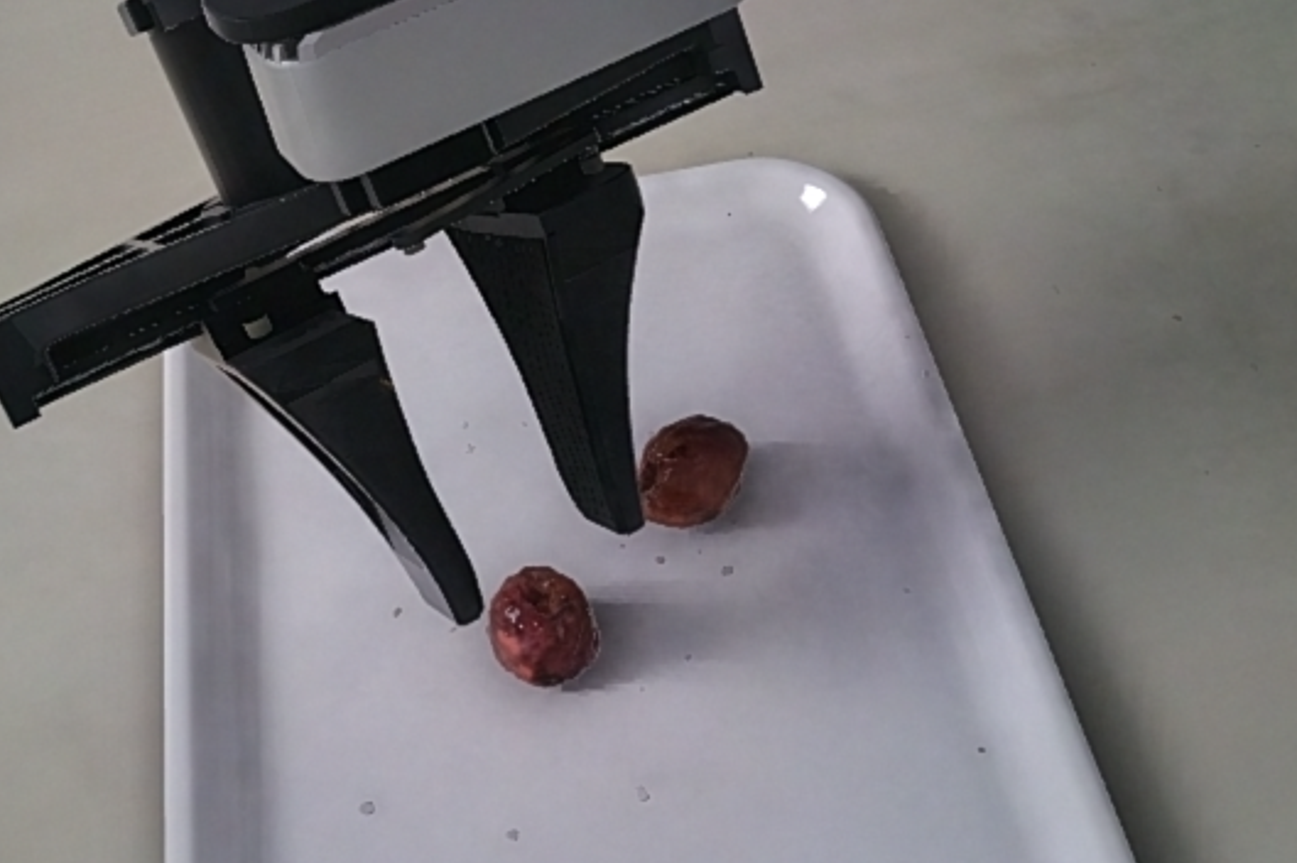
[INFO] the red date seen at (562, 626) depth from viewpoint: 35.3 cm.
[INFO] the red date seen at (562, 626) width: 2.4 cm.
